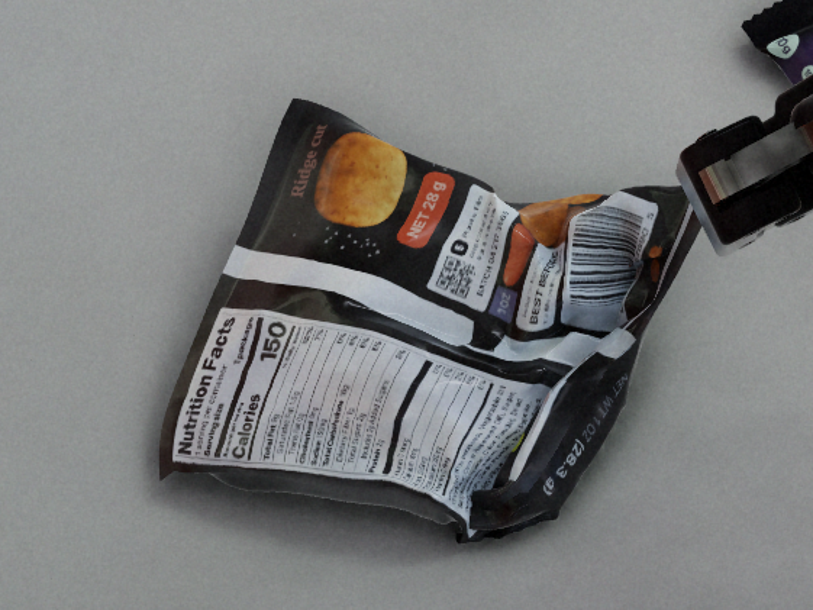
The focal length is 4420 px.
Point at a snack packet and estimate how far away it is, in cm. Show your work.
Location: (493, 305)
Opposite edges: (216, 286), (630, 381)
Apparent size = √((630 − 216)² + (381 − 286)²) = 425 px
Real size ≈ 12.6 cm
Distance from the camera = focal length × real size ÷ apparent size = 4420 × 12.6 ÷ 425 = 131.0 cm
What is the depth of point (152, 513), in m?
1.291
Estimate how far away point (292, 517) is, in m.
1.287
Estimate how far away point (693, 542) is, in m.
1.275
